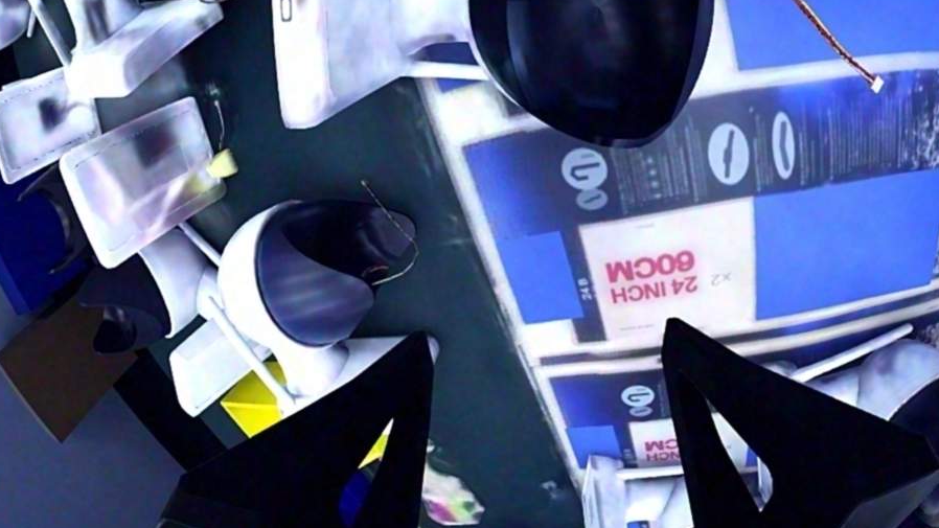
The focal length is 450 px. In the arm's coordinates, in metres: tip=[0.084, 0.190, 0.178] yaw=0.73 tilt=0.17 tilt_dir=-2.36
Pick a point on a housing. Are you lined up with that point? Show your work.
Housing: at (589, 42)
Where the gripper would land: (586, 132)
Offset right in the picture ~ 0.006 m
Offset up in the picture ~ 0.067 m
Picture right, in the arm's axes = (cos(yaw), sin(yaw)) = (cos(0.73), sin(0.73)) = (0.745, 0.667)
Picture up, in the arm's axes = (-sin(yaw), cos(yaw)) = (-0.667, 0.745)
Move = offset right * picture right + offset up * picture up = 0.006 * (0.745, 0.667) + 0.067 * (-0.667, 0.745) = (-0.040, 0.054) m
New position = tip + move = (0.084, 0.190) + (-0.040, 0.054) = (0.044, 0.244) m
Length of the move = sqrt((-0.040)**2 + 0.054**2) = 0.067 m
Lined up (within 0.02 m)? 0.067 >= 0.02, so no
